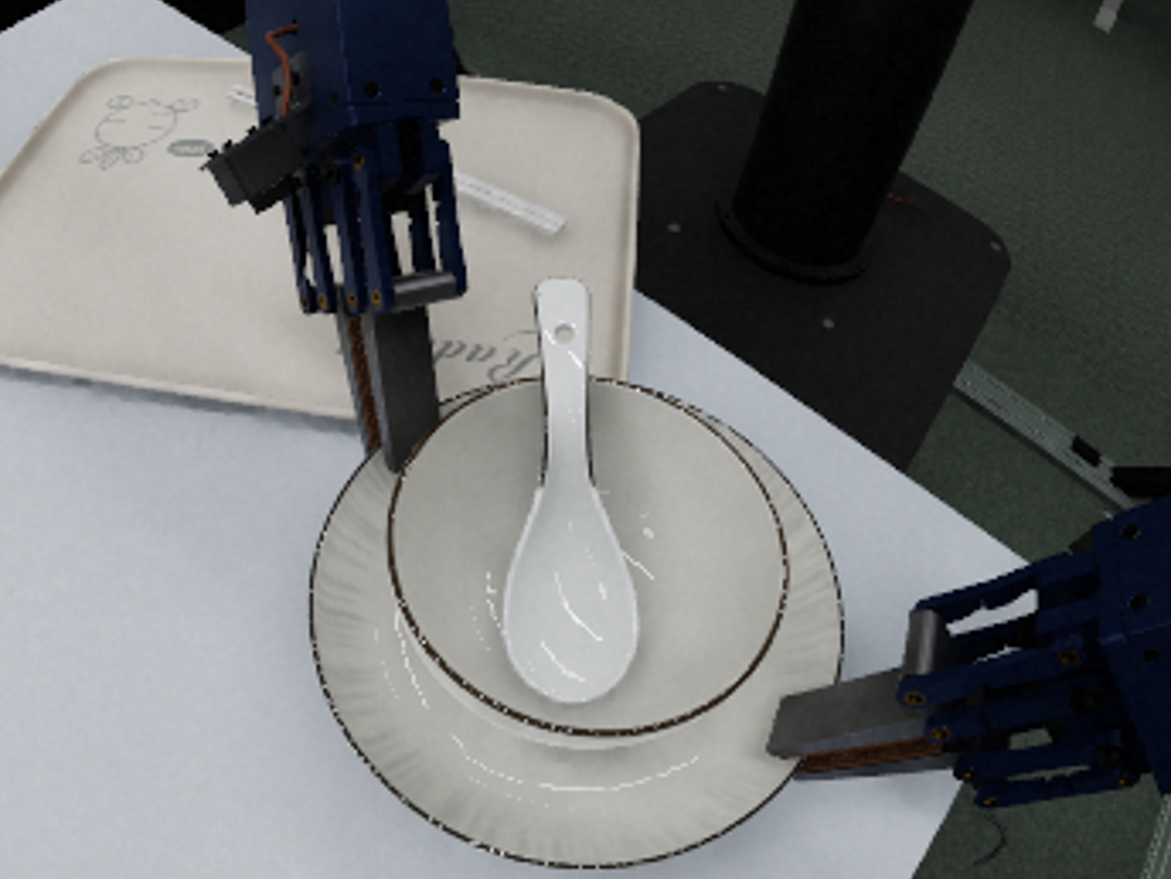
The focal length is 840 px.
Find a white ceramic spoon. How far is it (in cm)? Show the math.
Pixel: (590, 649)
Edge pixels: (571, 280), (571, 701)
Size in the image = 701 − 280 = 421 px
True size ≈ 13.4 cm
Depth = focal length × true size ÷ size in the image = 840 × 13.4 ÷ 421 = 26.7 cm
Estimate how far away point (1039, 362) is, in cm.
138.3
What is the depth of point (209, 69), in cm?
49.4
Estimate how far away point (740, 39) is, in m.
1.939
